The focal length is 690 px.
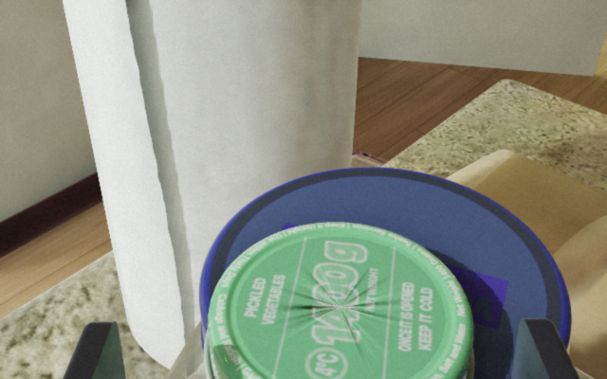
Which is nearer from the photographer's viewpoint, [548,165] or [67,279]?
[67,279]

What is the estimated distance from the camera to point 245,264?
0.641ft

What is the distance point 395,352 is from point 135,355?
0.878 ft

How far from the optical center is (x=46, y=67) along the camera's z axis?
1.71m

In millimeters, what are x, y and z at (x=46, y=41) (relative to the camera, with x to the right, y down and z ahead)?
(-621, -359, 1679)

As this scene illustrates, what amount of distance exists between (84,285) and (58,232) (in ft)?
5.14

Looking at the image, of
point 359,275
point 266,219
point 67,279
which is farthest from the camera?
point 67,279

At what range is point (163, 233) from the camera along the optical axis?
12.84 inches

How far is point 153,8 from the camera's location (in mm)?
261

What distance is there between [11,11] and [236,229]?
155.2 centimetres

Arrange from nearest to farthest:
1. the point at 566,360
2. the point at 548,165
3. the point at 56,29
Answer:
the point at 566,360 → the point at 548,165 → the point at 56,29

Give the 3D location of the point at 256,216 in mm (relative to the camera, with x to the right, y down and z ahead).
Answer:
(-16, 9, 237)

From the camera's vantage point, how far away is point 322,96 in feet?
0.99

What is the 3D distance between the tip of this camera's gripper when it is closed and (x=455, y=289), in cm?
4.4

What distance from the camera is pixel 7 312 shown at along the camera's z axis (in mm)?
1694

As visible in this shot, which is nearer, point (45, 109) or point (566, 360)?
point (566, 360)

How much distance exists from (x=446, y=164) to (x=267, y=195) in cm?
51.9

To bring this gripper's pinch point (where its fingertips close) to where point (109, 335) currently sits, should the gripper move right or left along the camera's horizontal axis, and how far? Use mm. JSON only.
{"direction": "left", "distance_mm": 44}

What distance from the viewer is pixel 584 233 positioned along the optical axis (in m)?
0.63

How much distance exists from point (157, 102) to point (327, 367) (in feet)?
0.51

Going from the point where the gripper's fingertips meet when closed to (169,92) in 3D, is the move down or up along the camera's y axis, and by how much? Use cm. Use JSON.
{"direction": "up", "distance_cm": 7.0}

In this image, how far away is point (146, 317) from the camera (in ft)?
1.25

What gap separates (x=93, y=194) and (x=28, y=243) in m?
0.23

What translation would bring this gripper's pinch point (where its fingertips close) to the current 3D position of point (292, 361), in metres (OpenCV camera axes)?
(-0.007, 0.012, 0.004)

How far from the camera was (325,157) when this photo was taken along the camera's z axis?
325 mm

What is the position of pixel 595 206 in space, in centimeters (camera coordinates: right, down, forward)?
(27.6, 1.6, 65.7)

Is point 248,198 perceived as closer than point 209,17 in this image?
No
